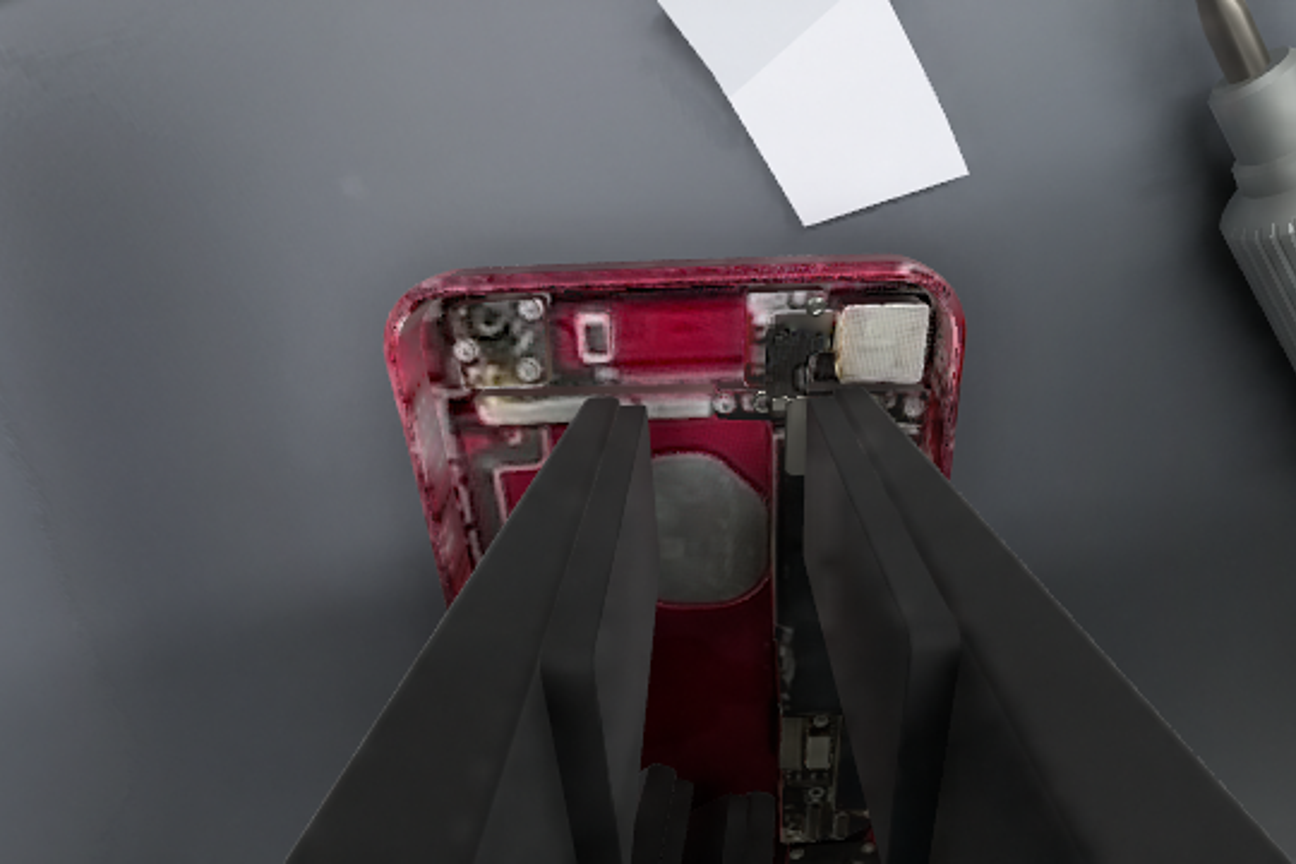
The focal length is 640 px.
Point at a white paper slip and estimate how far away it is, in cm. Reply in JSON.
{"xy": [855, 78], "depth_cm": 6.6}
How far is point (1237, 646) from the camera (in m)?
0.104
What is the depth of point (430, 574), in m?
0.091
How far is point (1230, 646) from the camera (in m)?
0.103
